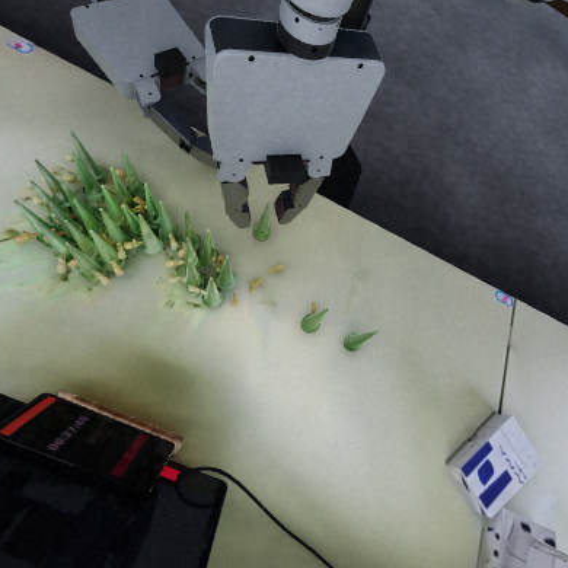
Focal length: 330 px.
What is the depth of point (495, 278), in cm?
166.5
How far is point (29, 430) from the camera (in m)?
0.328
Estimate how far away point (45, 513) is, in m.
0.279
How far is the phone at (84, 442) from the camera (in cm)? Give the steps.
Actual span ≈ 15.8 cm
Edges: (11, 414), (161, 471)
Apparent span = sqrt((161 - 11)^2 + (471 - 414)^2) = 160 px
Depth = focal length * actual span / apparent span = 330 * 15.8 / 160 = 32.6 cm
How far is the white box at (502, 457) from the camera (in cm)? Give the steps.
Actual span ≈ 14.4 cm
Edges: (464, 496), (525, 435)
Apparent span = sqrt((525 - 464)^2 + (496 - 435)^2) = 86 px
Depth = focal length * actual span / apparent span = 330 * 14.4 / 86 = 55.3 cm
